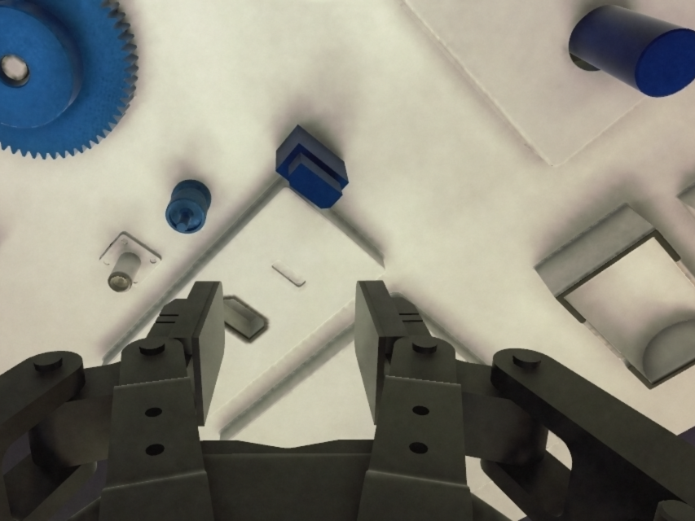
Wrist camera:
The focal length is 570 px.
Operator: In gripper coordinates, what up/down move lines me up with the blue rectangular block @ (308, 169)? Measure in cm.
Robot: 3.6 centimetres up
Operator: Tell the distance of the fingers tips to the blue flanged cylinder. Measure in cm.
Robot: 6.2 centimetres
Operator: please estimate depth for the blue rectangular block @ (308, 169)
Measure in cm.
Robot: 17.1 centimetres
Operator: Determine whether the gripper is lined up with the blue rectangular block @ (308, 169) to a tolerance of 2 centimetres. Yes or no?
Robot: no
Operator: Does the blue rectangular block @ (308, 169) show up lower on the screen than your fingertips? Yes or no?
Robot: no
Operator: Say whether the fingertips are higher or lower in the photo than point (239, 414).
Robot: higher
